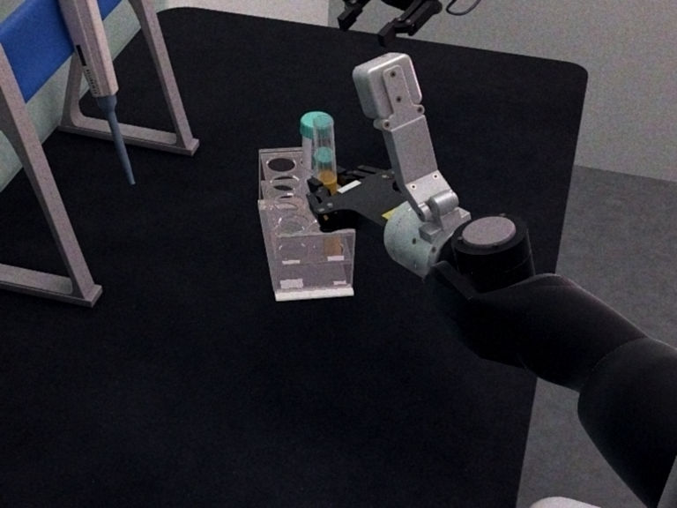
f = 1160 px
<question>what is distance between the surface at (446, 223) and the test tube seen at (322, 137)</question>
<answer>0.18 meters</answer>
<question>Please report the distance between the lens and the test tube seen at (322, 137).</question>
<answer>1.04 meters</answer>
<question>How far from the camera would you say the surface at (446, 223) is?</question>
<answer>0.91 meters</answer>
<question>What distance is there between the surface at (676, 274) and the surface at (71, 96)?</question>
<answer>1.57 meters</answer>
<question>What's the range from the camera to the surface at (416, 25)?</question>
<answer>1.11 meters</answer>
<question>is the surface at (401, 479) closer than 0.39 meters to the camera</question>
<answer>no</answer>
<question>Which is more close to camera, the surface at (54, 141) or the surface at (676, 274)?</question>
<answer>the surface at (54, 141)</answer>
